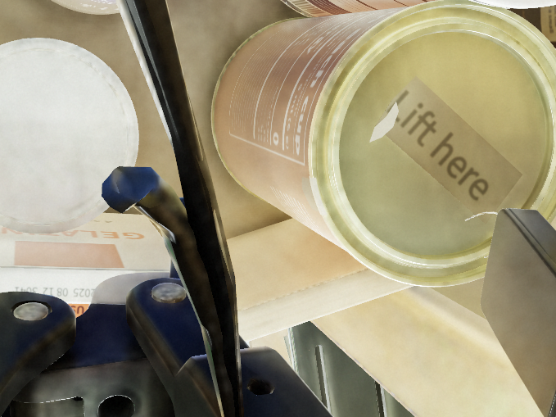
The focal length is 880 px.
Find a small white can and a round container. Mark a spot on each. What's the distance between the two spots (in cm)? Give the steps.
Small white can: at (53, 137), depth ≈ 28.8 cm
Round container: at (462, 147), depth ≈ 24.1 cm
Offset in the image plane ≈ 11.9 cm
Depth offset = 28.8 - 24.1 = 4.7 cm
Distance = sqrt(offset in the image plane^2 + depth offset^2) = sqrt(11.9^2 + 4.7^2) = 12.8 cm
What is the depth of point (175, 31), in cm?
34.5
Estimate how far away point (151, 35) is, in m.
0.064
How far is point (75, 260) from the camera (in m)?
0.272
